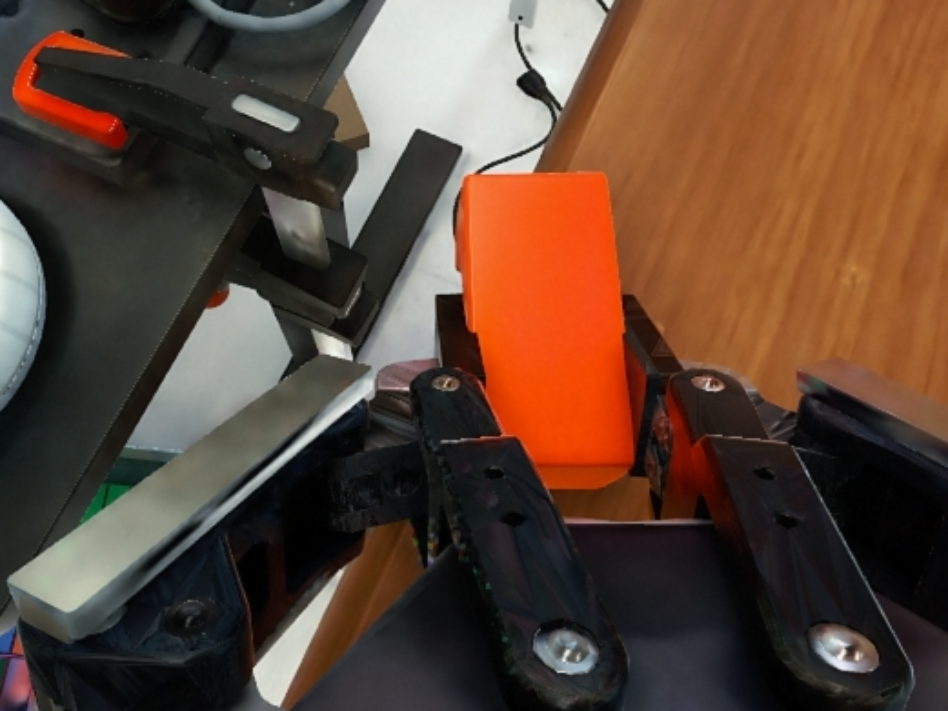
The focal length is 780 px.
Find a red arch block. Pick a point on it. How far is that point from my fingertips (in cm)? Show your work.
Where the fingertips would meet: at (528, 334), depth ≈ 16.9 cm
Red arch block: at (563, 399), depth ≈ 14.2 cm
Ahead = object depth - fingertip depth = 14.2 - 16.9 = -2.7 cm
Right of the fingertips ≈ 0.1 cm
Down from the fingertips ≈ 1.2 cm
Total distance = √(ahead² + right² + down²) = √((-2.7)² + 0.1² + 1.2²) = 3.0 cm
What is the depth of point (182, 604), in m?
0.08
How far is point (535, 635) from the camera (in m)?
0.07
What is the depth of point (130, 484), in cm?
91.8
